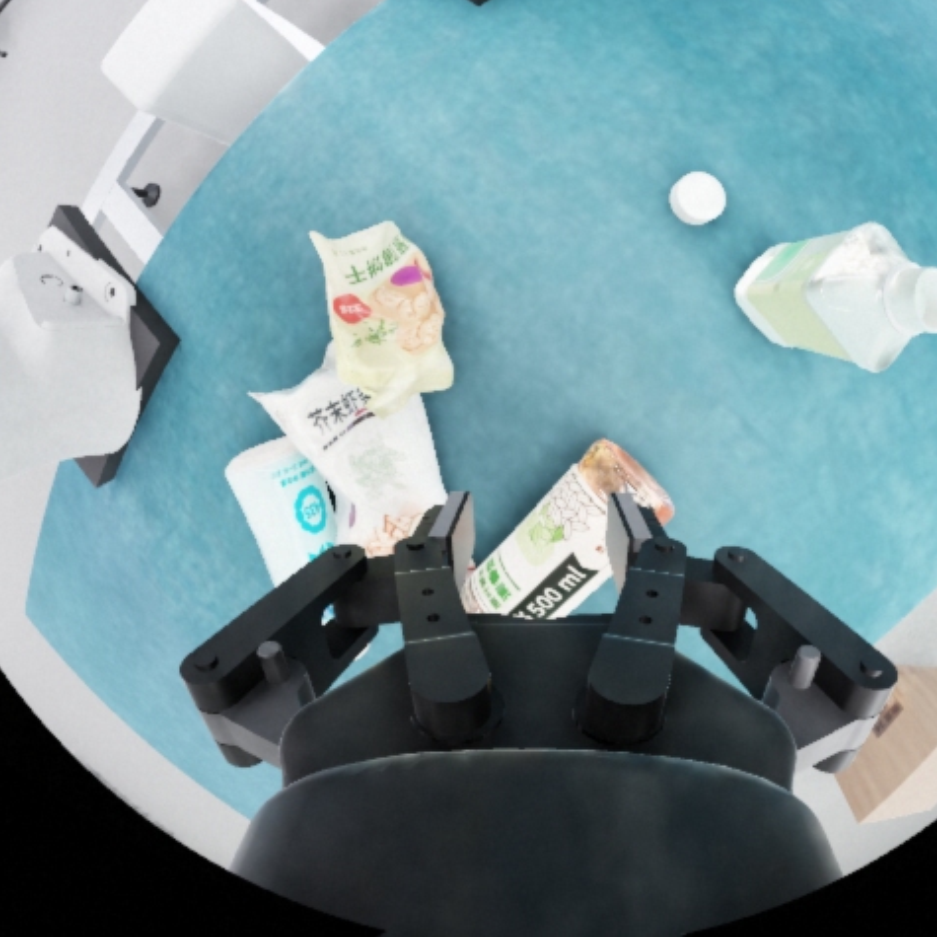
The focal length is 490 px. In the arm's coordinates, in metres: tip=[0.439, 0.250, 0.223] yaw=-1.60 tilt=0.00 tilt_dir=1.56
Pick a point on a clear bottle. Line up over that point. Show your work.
Clear bottle: pixel (815, 288)
Going straight down, the gripper lands at: (541, 414)
Error right in the image ≈ 0.124 m
Error up in the image ≈ 0.087 m
Image right, in the arm's axes = (cos(yaw), sin(yaw)) = (cos(-1.60), sin(-1.60)) = (-0.029, -1.000)
Image up, in the arm's axes = (-sin(yaw), cos(yaw)) = (1.000, -0.029)
Move = error right × image right + error up × image up = 0.124 × (-0.029, -1.000) + 0.087 × (1.000, -0.029) = (0.083, -0.127) m
Target = tip + move = (0.439, 0.250) + (0.083, -0.127) = (0.522, 0.123) m
Length of the move = √(0.083² + (-0.127)²) = 0.152 m
Lined up to begin with (within 0.02 m)? 0.152 ≥ 0.02, so no
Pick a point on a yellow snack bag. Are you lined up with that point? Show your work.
Yellow snack bag: pixel (367, 340)
Going straight down, the gripper lands at: (541, 414)
Error right in the image ≈ -0.089 m
Error up in the image ≈ 0.055 m
Image right, in the arm's axes = (cos(yaw), sin(yaw)) = (cos(-1.60), sin(-1.60)) = (-0.029, -1.000)
Image up, in the arm's axes = (-sin(yaw), cos(yaw)) = (1.000, -0.029)
Move = error right × image right + error up × image up = -0.089 × (-0.029, -1.000) + 0.055 × (1.000, -0.029) = (0.058, 0.087) m
Target = tip + move = (0.439, 0.250) + (0.058, 0.087) = (0.497, 0.337) m
Length of the move = √(0.058² + 0.087²) = 0.105 m
Lined up (within 0.02 m)? 0.105 ≥ 0.02, so no
